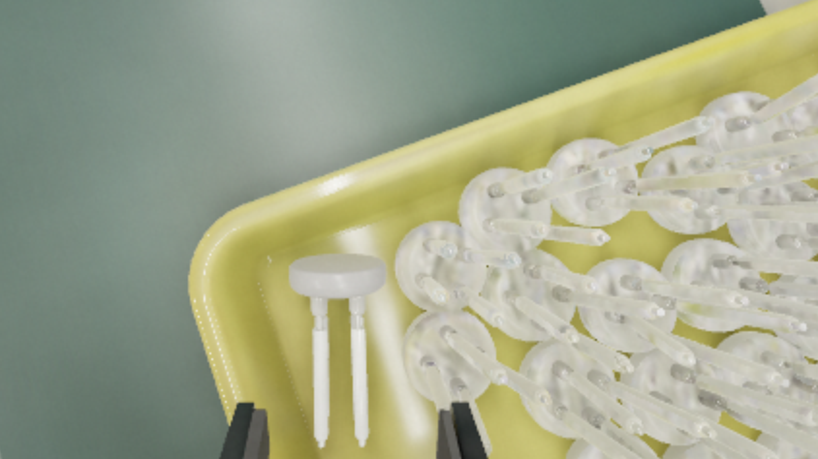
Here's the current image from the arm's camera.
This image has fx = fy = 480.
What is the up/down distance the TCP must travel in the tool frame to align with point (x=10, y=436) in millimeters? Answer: Down by 84 millimeters
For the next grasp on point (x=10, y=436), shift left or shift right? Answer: Left
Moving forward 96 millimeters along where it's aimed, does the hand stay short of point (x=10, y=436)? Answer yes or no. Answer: No
